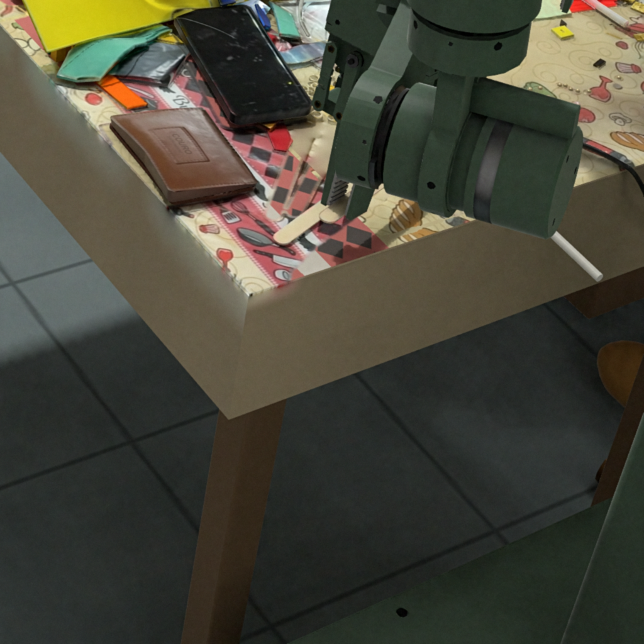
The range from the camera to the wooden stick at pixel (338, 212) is 4.8 ft.
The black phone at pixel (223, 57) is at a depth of 5.4 ft.
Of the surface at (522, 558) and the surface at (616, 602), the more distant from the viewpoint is the surface at (522, 558).
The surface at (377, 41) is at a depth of 4.6 ft.
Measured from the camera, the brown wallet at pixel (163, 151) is 5.0 ft away.
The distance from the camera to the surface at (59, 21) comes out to 5.3 ft.
